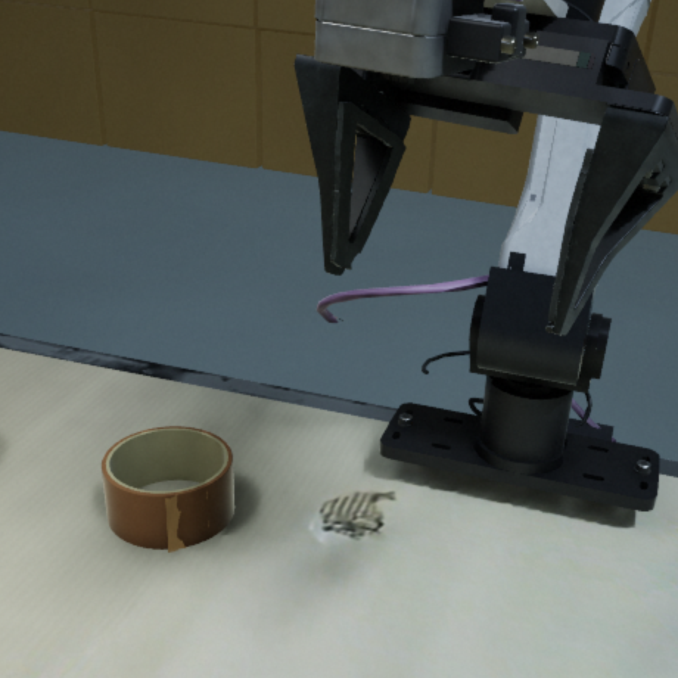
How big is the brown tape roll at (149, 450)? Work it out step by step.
Real span ~ 8.4 cm
Opposite edges: (104, 492), (234, 485)
Apparent span = sqrt((234 - 104)**2 + (492 - 485)**2) = 130 px
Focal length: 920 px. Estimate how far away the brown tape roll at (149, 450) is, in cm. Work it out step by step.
Distance = focal length * real span / apparent span = 920 * 8.4 / 130 = 59.4 cm
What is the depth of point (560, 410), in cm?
63.4
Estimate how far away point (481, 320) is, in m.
0.59
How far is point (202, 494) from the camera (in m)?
0.60
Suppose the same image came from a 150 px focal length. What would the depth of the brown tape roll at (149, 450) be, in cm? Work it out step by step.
Distance = focal length * real span / apparent span = 150 * 8.4 / 130 = 9.7 cm
